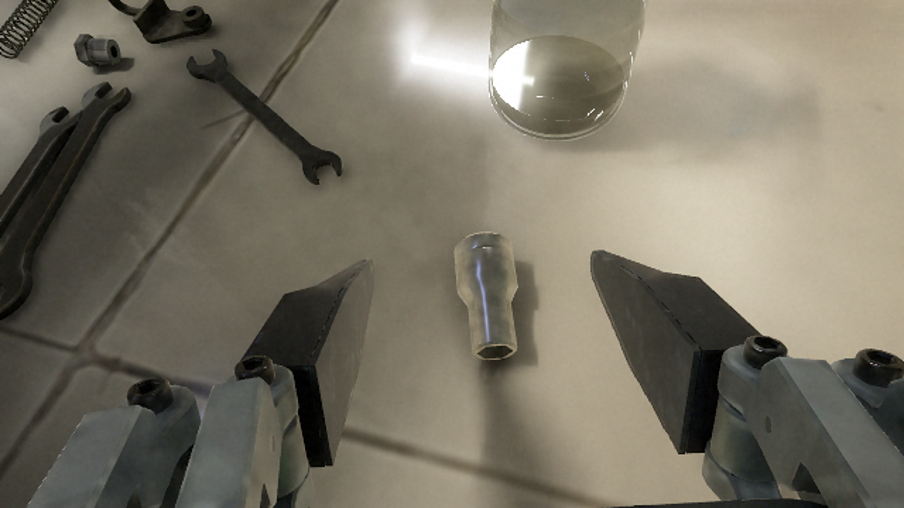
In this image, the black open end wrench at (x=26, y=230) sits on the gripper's left.
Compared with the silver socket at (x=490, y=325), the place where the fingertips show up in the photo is higher.
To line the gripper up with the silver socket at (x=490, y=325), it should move 0.4 cm right and 2.8 cm down.
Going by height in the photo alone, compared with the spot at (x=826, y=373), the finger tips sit higher.
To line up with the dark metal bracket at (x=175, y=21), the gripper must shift left.
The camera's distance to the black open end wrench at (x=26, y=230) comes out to 20.9 cm.
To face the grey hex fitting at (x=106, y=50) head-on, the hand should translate 18.3 cm left and 5.2 cm up.
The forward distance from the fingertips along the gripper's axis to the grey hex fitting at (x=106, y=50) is 15.6 cm.
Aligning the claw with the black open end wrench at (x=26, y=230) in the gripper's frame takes 18.0 cm left and 1.5 cm down.
